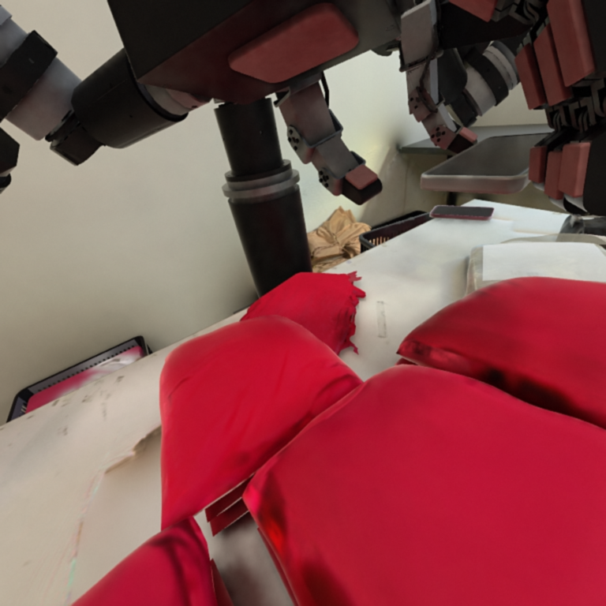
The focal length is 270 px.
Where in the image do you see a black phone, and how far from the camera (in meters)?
[510, 155], 0.249 meters

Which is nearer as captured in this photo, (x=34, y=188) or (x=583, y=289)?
(x=583, y=289)

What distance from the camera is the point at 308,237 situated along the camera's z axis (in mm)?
1651

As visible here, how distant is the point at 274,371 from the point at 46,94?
0.300m

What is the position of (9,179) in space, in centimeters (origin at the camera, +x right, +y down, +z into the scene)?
(-29.9, -12.5, 27.1)

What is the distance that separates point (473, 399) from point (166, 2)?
283mm

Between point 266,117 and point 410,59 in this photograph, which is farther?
point 266,117

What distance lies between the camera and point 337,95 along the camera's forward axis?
1.415m

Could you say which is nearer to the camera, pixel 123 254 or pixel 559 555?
pixel 559 555

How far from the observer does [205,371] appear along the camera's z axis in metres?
0.267

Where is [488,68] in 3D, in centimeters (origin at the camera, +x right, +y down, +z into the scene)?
(36.7, -46.3, 52.7)

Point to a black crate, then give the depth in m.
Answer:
(26,393), 1.215 m

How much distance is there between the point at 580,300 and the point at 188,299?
150.4 cm

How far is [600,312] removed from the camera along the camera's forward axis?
0.218m

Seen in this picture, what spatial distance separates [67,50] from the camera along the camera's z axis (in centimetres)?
87.0

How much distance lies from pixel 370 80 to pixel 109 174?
1.416 m

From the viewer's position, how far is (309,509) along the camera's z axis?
148mm

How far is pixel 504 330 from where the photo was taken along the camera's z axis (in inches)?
9.16

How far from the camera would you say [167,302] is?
140.7 cm
